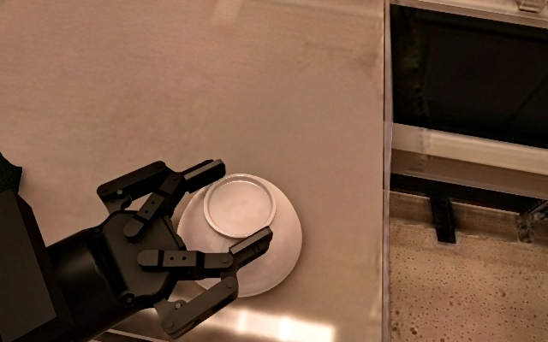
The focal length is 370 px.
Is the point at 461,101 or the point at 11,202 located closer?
the point at 11,202

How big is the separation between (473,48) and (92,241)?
0.888m

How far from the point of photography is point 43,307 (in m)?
0.190

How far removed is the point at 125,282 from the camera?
0.265 m

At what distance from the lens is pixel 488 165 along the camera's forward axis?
1016 mm

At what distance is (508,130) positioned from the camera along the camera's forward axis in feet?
3.377

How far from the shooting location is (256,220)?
1.054 feet

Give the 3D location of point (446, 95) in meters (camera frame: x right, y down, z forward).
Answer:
(0.452, -0.199, 0.962)

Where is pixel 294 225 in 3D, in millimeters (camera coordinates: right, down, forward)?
(19, 52, 352)

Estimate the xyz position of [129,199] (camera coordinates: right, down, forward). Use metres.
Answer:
(-0.123, 0.024, 0.312)

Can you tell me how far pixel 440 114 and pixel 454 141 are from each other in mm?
96

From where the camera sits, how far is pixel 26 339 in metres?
0.188

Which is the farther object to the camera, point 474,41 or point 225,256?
point 474,41

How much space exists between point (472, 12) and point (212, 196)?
70.8 centimetres

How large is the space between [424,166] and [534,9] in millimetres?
457

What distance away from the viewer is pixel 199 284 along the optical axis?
1.133 feet

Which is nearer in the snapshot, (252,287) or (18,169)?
(252,287)

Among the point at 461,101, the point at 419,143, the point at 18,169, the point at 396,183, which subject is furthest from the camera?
the point at 396,183

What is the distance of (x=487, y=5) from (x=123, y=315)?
0.851 metres

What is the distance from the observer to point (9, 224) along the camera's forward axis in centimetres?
21.4

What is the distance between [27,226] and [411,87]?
93.1cm

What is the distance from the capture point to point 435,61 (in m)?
0.885

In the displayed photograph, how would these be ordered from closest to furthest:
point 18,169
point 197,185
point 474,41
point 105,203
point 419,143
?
1. point 105,203
2. point 197,185
3. point 18,169
4. point 474,41
5. point 419,143
